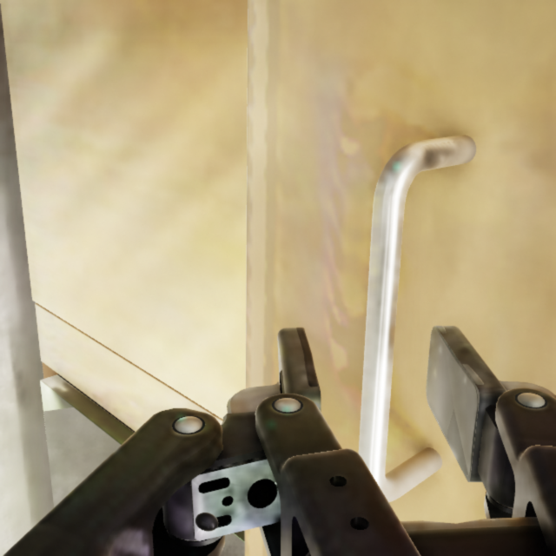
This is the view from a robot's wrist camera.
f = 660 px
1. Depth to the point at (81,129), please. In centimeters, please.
Approx. 64.0 cm.
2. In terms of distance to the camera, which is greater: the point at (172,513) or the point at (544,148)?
The point at (544,148).
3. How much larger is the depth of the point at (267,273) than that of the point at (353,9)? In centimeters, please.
Approx. 5.6 cm.
